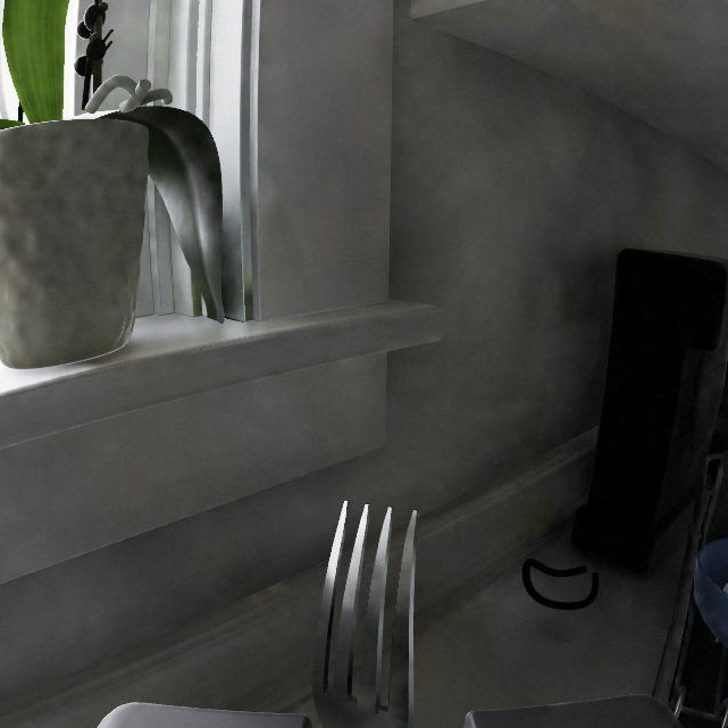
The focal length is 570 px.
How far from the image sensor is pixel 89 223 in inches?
8.47

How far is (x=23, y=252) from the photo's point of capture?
204 millimetres

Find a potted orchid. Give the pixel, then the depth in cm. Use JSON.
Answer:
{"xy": [66, 243], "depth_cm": 21.1}

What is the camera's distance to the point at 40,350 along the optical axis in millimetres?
222

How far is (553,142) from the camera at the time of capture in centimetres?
48.2

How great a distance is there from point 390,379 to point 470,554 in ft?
0.649

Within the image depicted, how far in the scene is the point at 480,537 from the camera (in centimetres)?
49.6

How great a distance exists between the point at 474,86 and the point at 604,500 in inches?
15.67

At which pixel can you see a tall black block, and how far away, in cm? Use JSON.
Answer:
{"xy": [657, 323], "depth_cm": 45.2}

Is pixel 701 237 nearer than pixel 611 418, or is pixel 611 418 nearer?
pixel 611 418

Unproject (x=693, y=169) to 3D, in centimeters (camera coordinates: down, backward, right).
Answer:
(-31.6, -74.2, 49.6)

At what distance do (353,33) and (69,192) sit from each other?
0.192 metres

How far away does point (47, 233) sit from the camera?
205mm

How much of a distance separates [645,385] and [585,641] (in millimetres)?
231

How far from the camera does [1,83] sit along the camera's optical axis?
0.640ft

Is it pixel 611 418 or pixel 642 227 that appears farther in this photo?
pixel 642 227

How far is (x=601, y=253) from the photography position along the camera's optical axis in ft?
1.910

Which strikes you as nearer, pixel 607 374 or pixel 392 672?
pixel 392 672

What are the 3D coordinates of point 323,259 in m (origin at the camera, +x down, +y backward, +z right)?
(-0.060, -0.324, -0.023)
